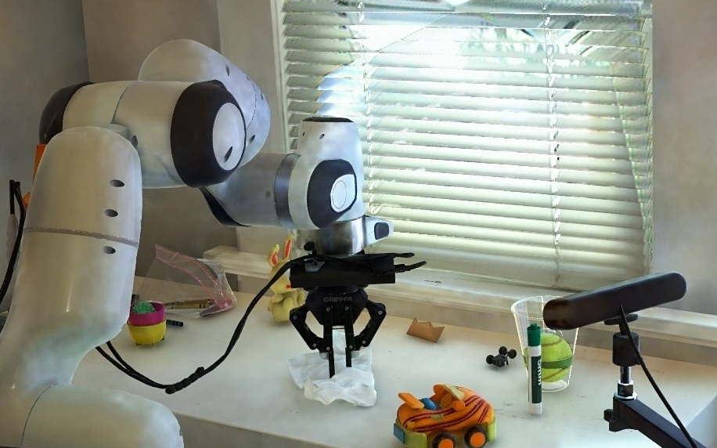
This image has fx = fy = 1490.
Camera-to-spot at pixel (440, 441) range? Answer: In camera coordinates, the spot at pixel (440, 441) has a depth of 1.79 m.
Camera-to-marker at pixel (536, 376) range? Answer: In camera coordinates, the marker at pixel (536, 376) has a depth of 1.90 m.
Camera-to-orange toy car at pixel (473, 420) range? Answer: In camera coordinates, the orange toy car at pixel (473, 420) has a depth of 1.81 m.
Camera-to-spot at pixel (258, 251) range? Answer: In camera coordinates, the spot at pixel (258, 251) has a depth of 2.42 m.
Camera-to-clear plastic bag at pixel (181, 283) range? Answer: In camera coordinates, the clear plastic bag at pixel (181, 283) has a depth of 2.35 m.
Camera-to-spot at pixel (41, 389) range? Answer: In camera coordinates, the spot at pixel (41, 389) has a depth of 1.40 m.
